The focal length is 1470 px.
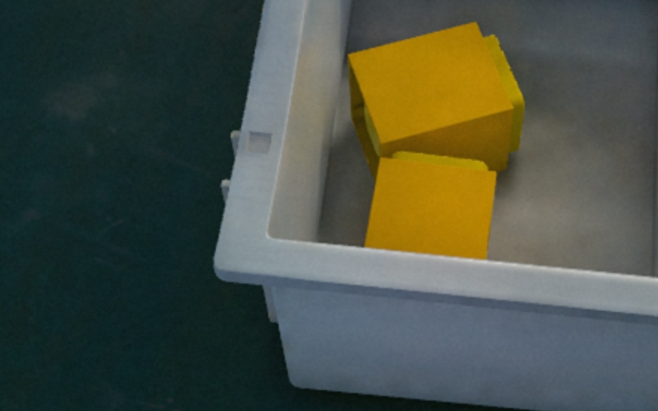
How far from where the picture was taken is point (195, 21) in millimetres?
468

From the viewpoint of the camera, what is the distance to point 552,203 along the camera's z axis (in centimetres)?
42.4

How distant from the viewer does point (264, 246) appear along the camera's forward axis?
1.096 ft

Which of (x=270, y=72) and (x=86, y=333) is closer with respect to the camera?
(x=270, y=72)

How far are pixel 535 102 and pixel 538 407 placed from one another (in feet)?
0.326

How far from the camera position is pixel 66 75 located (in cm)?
45.9

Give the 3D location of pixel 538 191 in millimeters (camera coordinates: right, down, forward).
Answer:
(61, -4, 426)

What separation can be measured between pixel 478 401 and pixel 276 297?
71mm

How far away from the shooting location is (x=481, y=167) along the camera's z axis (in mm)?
398

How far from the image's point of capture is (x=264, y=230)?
13.24 inches

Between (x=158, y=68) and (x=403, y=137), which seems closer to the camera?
(x=403, y=137)

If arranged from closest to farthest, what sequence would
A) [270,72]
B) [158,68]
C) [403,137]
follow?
[270,72]
[403,137]
[158,68]

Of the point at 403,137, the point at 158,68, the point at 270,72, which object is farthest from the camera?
the point at 158,68

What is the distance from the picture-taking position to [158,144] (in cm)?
44.5

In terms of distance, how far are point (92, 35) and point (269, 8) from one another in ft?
0.374

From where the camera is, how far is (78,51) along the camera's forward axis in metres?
0.464

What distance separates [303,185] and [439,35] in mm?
65

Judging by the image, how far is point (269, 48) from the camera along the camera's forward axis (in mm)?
363

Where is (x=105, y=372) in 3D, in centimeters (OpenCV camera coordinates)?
(-6.1, 4.6, 40.7)

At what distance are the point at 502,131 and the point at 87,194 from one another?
0.405 feet

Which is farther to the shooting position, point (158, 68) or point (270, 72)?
point (158, 68)

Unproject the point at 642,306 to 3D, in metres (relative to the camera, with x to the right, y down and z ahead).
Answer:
(0.070, 0.022, 0.323)

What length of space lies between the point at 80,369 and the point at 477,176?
4.77 inches
